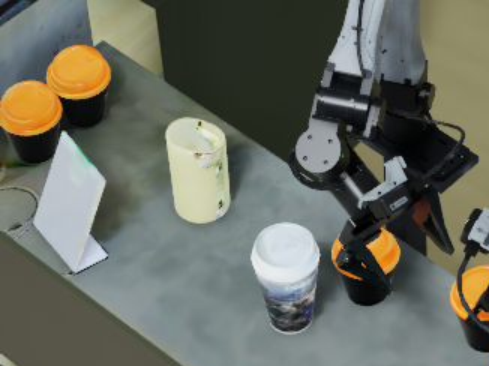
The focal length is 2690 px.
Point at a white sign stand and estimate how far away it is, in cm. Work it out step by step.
Location: (81, 185)
Endpoints: (66, 133), (71, 268)
Size in the image = √((71 - 66)² + (268 - 133)²) = 135 px
True size ≈ 18.2 cm
Depth = focal length × true size / size in the image = 2690 × 18.2 / 135 = 362.7 cm
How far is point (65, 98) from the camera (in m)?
3.725
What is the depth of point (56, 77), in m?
3.721
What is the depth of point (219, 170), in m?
3.616
